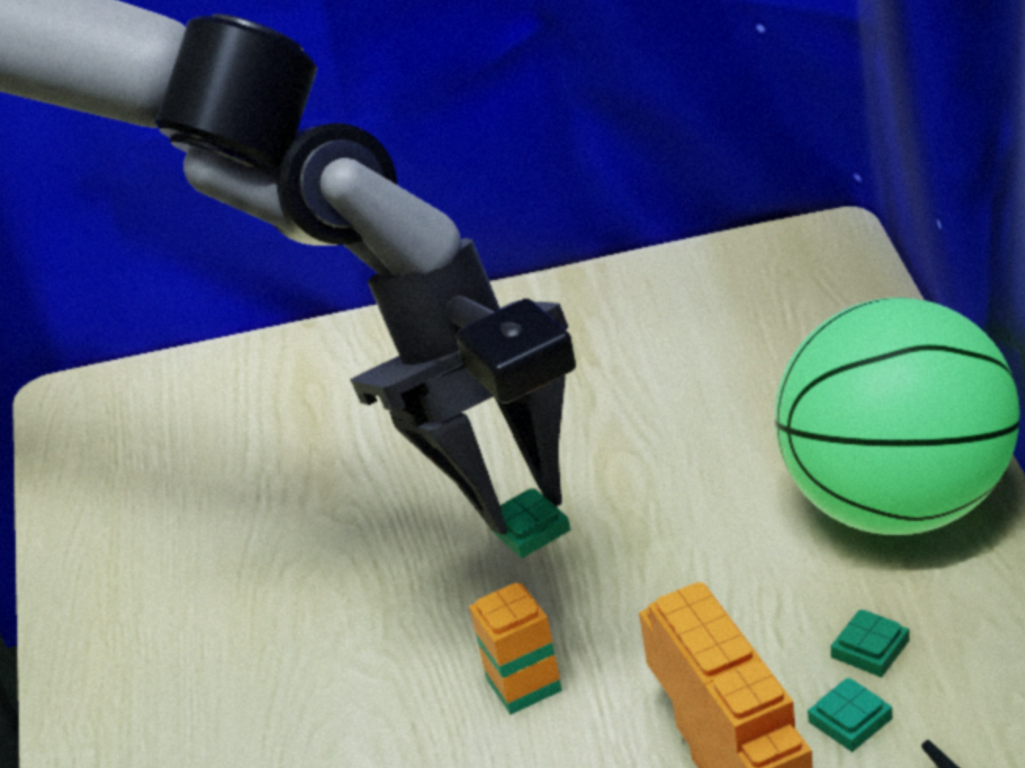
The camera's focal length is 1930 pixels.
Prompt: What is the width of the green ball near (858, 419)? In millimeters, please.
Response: Approximately 134 millimeters.

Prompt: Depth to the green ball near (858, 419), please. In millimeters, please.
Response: Approximately 1038 millimeters.

